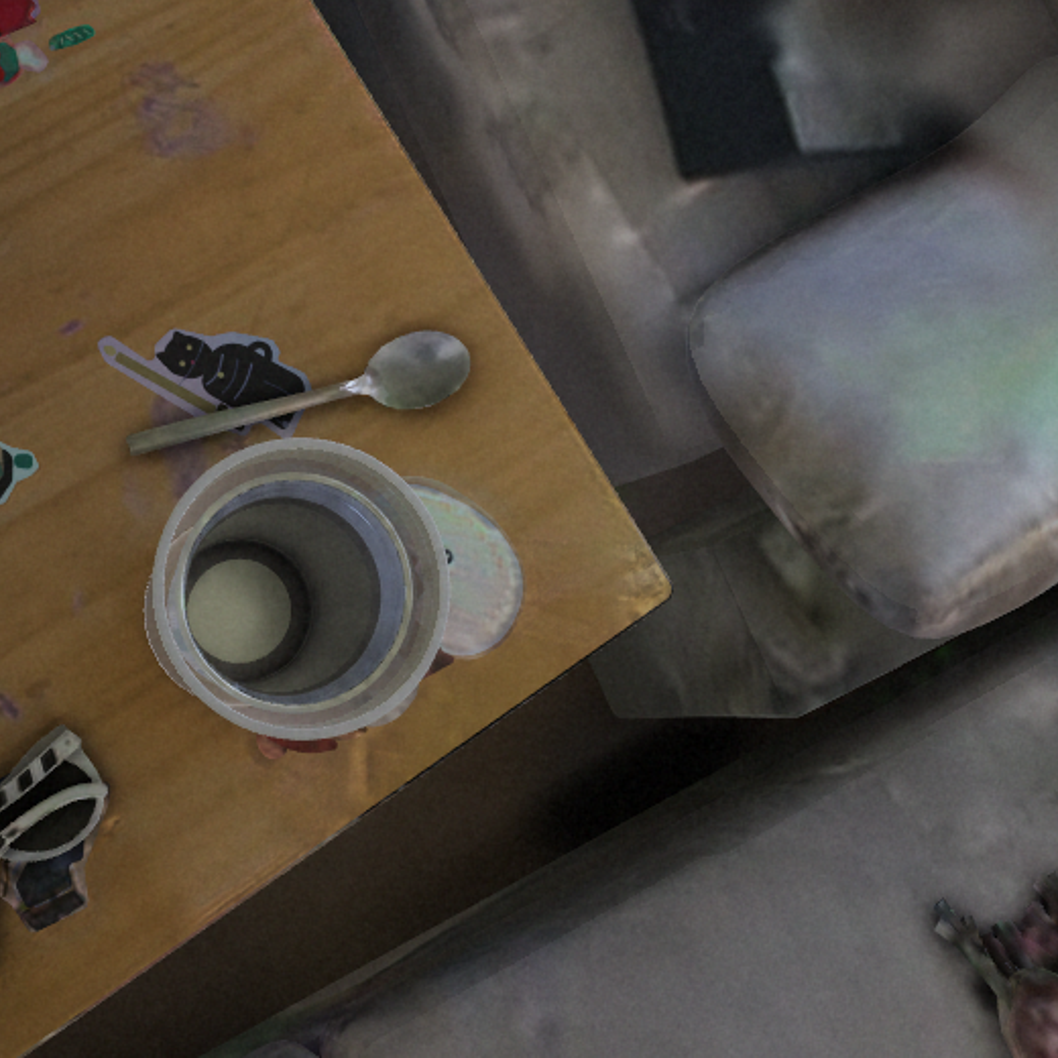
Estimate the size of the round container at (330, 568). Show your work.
True span ≈ 9.5 cm
Edge pixels: (240, 699), (347, 484)
Apparent span = √((347 - 240)² + (699 - 484)²) = 240 px
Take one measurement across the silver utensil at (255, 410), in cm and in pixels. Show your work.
True span ≈ 16.3 cm
Edge pixels: (128, 442), (469, 357)
Apparent span = √((469 - 128)² + (442 - 357)²) = 351 px
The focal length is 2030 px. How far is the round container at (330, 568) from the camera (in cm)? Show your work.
Depth = focal length · true span / apparent span = 2030 · 9.5 / 240 = 80.4 cm
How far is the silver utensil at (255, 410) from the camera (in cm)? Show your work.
Depth = focal length · true span / apparent span = 2030 · 16.3 / 351 = 94.3 cm
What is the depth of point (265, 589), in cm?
92.1
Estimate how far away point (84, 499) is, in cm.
90.3
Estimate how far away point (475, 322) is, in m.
0.98
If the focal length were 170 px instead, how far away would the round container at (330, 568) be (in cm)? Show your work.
Depth = focal length · true span / apparent span = 170 · 9.5 / 240 = 6.7 cm
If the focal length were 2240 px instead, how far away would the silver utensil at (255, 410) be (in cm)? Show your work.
Depth = focal length · true span / apparent span = 2240 · 16.3 / 351 = 104.0 cm
